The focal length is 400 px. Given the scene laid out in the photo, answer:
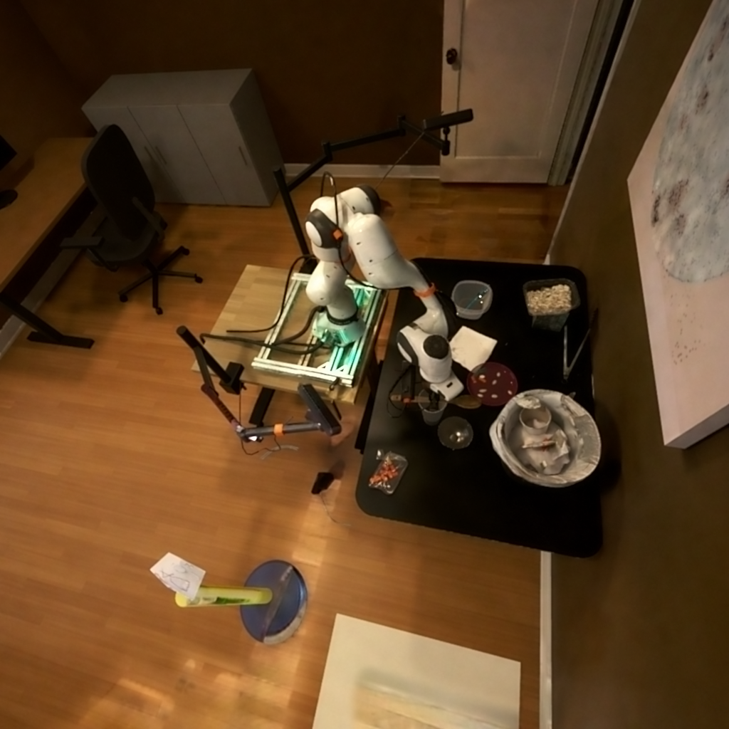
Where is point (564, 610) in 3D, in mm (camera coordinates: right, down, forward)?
(760, 933, 1522)

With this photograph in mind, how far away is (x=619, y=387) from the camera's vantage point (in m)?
1.277

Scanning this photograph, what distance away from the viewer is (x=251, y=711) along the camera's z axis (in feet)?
5.623

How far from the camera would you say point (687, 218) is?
0.892 meters

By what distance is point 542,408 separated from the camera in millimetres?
1241

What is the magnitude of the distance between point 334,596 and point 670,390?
1.657 metres

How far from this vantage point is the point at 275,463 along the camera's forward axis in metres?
2.254

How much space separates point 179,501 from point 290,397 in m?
0.830

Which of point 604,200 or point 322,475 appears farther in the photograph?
point 322,475

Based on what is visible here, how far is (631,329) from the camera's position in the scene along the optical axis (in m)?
1.239

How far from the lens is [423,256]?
2.878 metres

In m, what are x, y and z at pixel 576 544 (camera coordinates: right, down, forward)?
(0.661, 0.561, 1.253)

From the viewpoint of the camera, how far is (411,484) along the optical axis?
141.1 cm

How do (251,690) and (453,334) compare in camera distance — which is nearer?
(453,334)

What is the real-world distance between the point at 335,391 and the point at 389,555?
0.929m

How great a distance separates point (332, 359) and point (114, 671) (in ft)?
5.857

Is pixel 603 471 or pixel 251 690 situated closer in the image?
pixel 603 471
